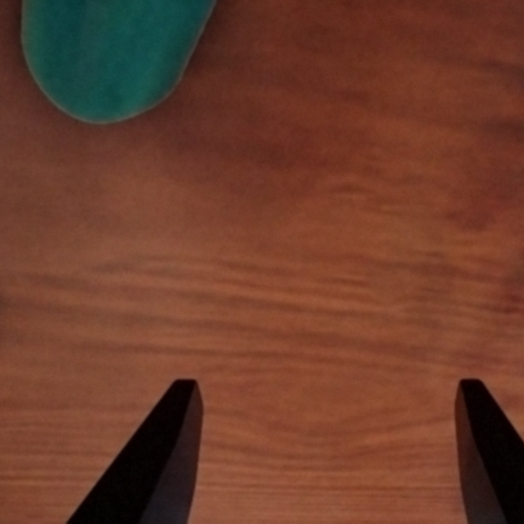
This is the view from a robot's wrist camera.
sideways move needed to align with the point at (278, 98)?
It's 0.9 cm to the left.
The gripper must shift which way to line up with the point at (383, 49), left or right?
Pretty sure it's right.
Is the point at (78, 244) right of the gripper or left of it?
From what I can see, left.
How much does the wrist need to advance for the fingertips to be even with the point at (78, 244)?
Approx. 2.8 cm.
How far is the point at (278, 98) from me, looking through this camera?
It's 11.8 cm away.
